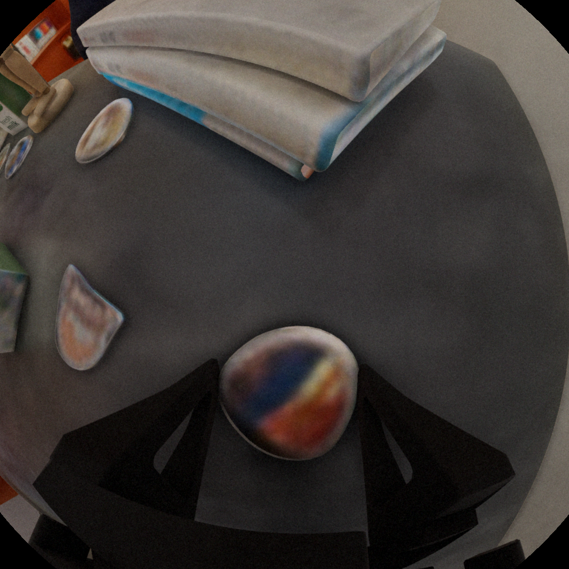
The z-distance from the camera to the flat fan-shaped trinket at (81, 344) is 12.0 cm.
Depth-wise, of pixel (280, 427) and the small cream oval trinket at (114, 130), the nearer is pixel (280, 427).
The estimated distance from the flat fan-shaped trinket at (81, 344) to the small cream oval trinket at (114, 130) is 15.5 cm.
Pixel (40, 380) is at a depth of 12.2 cm.
Pixel (258, 227) and pixel (40, 380) are 20.9 cm apart.
Relative to pixel (283, 401), pixel (256, 216) is further back by 2.2 cm.
